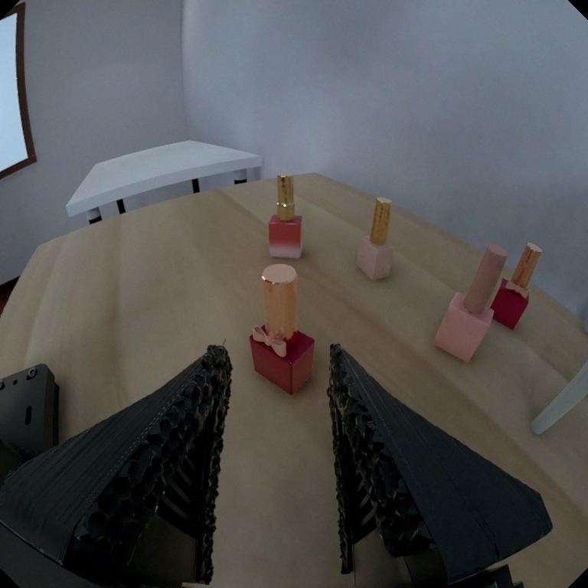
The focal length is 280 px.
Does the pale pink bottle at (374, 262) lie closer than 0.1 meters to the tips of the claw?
No

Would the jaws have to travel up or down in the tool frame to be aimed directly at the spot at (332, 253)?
down

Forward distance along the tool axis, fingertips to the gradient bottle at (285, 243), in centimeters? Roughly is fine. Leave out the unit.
19

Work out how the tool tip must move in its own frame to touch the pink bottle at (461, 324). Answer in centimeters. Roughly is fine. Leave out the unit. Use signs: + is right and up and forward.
(12, -3, 6)

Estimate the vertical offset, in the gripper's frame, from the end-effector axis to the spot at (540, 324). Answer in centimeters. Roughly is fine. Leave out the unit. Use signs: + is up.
-6

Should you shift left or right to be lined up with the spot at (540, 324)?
right

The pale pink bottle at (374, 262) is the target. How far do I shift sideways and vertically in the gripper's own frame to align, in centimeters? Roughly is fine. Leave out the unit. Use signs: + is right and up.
(8, -3)

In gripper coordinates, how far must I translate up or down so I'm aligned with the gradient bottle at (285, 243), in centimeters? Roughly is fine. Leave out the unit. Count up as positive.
-3

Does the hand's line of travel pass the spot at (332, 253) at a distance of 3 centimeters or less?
No

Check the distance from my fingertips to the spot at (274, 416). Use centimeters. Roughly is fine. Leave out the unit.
7

